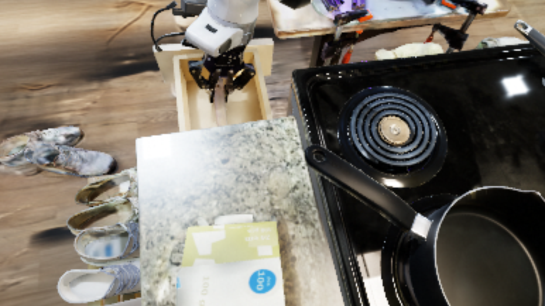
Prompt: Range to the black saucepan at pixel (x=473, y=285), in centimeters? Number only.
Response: 45.7

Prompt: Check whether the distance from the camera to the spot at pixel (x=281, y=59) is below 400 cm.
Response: yes

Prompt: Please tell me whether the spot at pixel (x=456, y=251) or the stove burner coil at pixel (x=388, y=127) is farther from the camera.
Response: stove burner coil at pixel (x=388, y=127)

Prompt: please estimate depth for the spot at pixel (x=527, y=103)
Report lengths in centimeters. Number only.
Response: 61.1

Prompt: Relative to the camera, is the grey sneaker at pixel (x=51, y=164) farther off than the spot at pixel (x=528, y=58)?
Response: yes

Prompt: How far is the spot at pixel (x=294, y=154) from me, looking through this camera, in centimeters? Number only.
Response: 61.3

